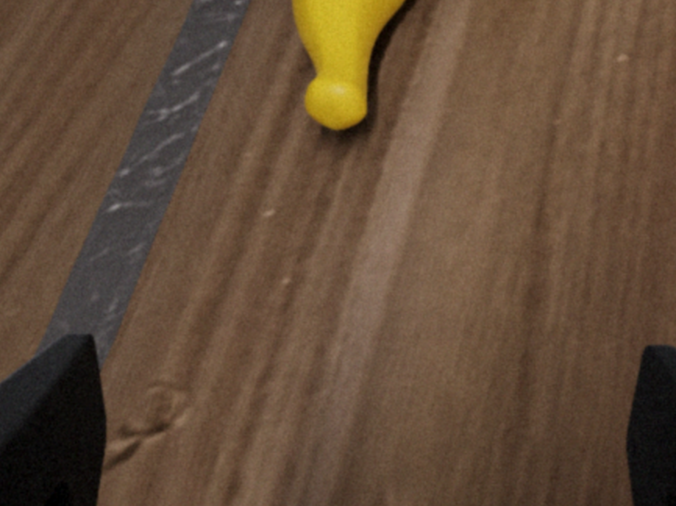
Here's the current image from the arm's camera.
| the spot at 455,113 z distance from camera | 31.4 centimetres |
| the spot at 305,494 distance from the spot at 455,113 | 11.5 centimetres |
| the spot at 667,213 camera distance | 27.3 centimetres |
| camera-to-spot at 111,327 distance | 31.0 centimetres |
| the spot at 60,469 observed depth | 10.3 centimetres |
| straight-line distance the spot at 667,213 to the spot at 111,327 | 14.9 centimetres |
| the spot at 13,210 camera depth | 35.1 centimetres |
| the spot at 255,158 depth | 32.9 centimetres |
